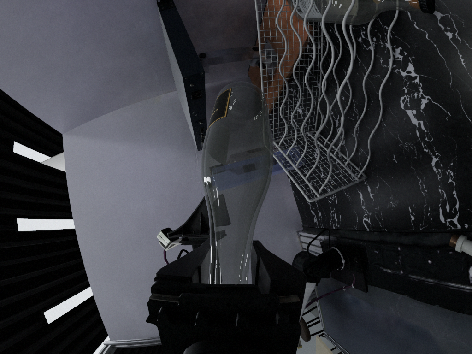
From the hand camera's perspective, the white wire rack at <353, 56> is offset from the gripper centerline by 8.7 in up.
Counting only the direction the gripper points, the white wire rack at <353, 56> is ahead of the jaw tips by 0.9 in.
To grasp the white wire rack at <353, 56>, the jaws have to slide right.
